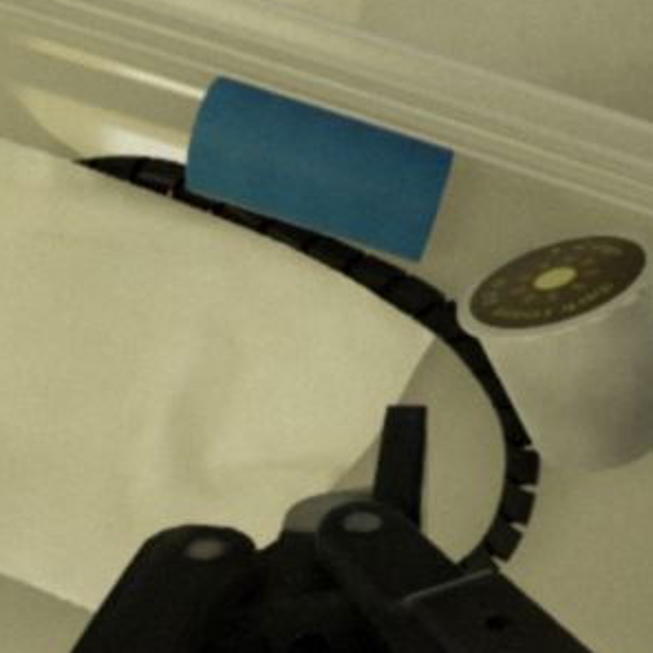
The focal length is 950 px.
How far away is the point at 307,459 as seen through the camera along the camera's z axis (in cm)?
26.4

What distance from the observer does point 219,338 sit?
0.257 m

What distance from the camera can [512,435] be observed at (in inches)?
9.98

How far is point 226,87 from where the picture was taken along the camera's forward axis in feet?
0.740

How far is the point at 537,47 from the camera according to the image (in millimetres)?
234

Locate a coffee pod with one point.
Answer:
[576, 307]

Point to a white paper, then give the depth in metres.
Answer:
(84, 382), 0.265 metres

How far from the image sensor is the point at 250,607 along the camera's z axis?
0.364 feet

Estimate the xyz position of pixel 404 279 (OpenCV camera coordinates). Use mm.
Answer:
(21, -12, 246)

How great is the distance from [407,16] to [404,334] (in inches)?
3.11

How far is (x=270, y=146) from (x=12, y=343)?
95mm

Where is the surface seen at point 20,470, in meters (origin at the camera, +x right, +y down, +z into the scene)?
(-0.084, 0.040, 0.271)

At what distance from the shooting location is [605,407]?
0.215 m

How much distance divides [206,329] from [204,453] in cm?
3.7

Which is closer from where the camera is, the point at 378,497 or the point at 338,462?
the point at 378,497

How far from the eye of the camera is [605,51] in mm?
232

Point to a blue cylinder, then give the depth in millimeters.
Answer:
(389, 177), 219 millimeters

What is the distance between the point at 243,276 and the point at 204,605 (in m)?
0.153
